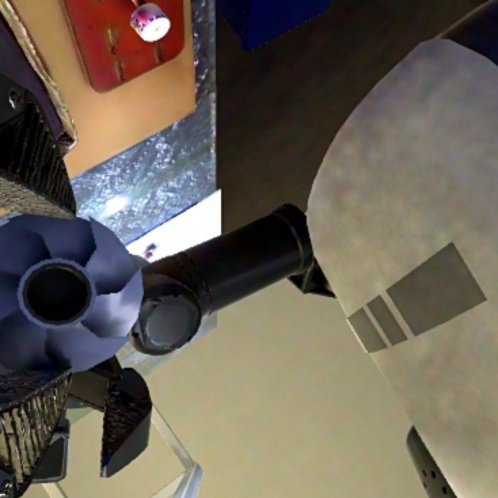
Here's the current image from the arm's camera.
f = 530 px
| the red slotted plate at x=126, y=4 depth | 0.425 meters |
| the red slotted plate at x=126, y=4 vertical displacement from fingertip boresight, wrist camera | 0.231 meters up |
